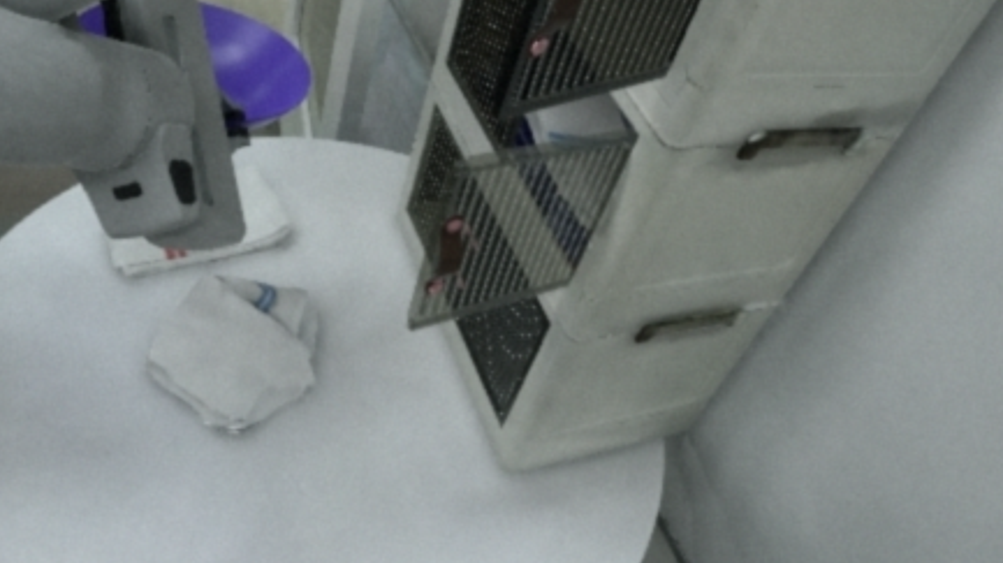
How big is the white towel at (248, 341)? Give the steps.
True size ≈ 19.4 cm
Opposite edges: (191, 407), (297, 287)
Size in pixels = √((297 − 191)² + (407 − 287)²) = 160 px
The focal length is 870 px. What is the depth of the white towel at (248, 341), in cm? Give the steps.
Distance from the camera = focal length × true size ÷ size in pixels = 870 × 19.4 ÷ 160 = 105.5 cm
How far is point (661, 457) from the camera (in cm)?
117.6
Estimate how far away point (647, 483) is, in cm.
114.0
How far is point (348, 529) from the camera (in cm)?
97.4
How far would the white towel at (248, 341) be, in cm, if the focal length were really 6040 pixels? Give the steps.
Distance from the camera = focal length × true size ÷ size in pixels = 6040 × 19.4 ÷ 160 = 732.3 cm
